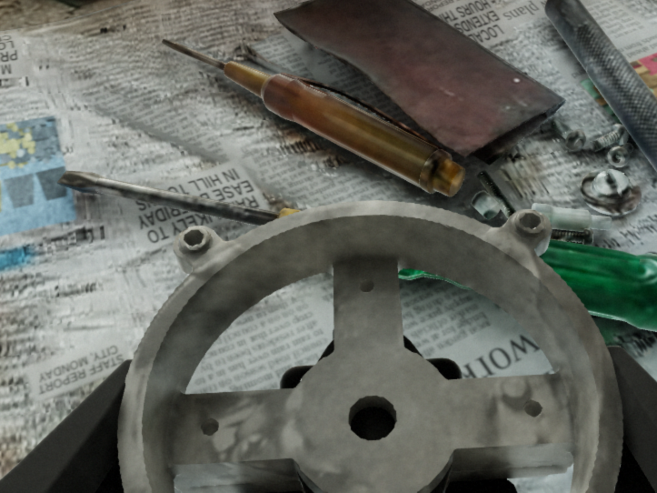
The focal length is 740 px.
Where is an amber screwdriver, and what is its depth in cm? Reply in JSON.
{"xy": [276, 95], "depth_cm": 24.2}
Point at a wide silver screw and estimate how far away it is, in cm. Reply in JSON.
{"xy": [622, 191], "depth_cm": 22.3}
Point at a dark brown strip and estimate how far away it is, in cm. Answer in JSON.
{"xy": [469, 107], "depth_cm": 23.7}
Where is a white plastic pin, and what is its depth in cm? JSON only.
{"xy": [562, 222], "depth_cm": 21.5}
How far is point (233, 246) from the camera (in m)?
0.137
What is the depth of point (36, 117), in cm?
25.3
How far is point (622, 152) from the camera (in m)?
0.232
